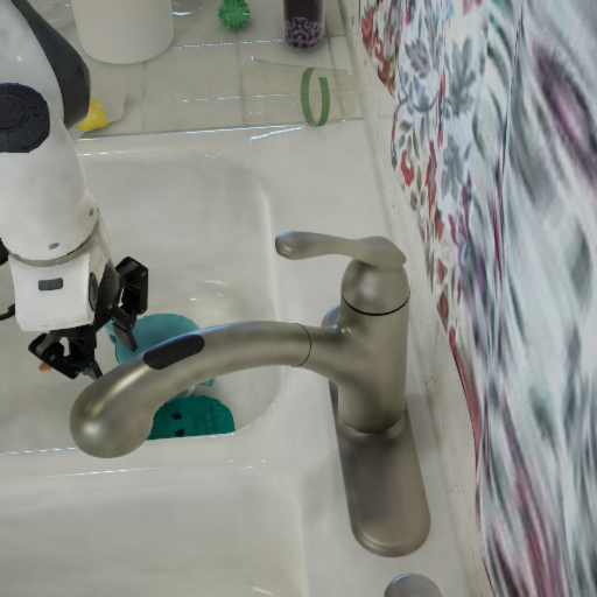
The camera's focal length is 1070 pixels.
Operator: Would you say the surface at x=84, y=366 sits under 58 cm away from the camera? Write 1 for yes and 0 for no.
Robot: 0
Operator: Where along the depth axis is the surface at x=399, y=463, counting from the camera? Roughly is fine.
Robot: 86 cm
Operator: What distance separates the faucet at pixel x=121, y=407 from the camera? Roughly is fine.
Robot: 68 cm
Operator: In the actual world, the surface at x=84, y=366 is how far from the surface at x=404, y=86? Roughly is fine.
Robot: 57 cm
Operator: From where this photo was taken, how far away is the surface at x=473, y=373? Roughly is fine.
Robot: 50 cm
Operator: How far away does the surface at x=518, y=325 sit from the point where this was shot? Roughly is fine.
Robot: 40 cm
Operator: From the surface at x=402, y=12, how far is the faucet at pixel x=121, y=407? Roughly is fine.
Robot: 30 cm
Operator: Is the distance from the camera to the surface at x=400, y=512 smaller than the distance from the camera to the surface at x=402, y=12? Write 1 for yes and 0 for no.
Robot: 0
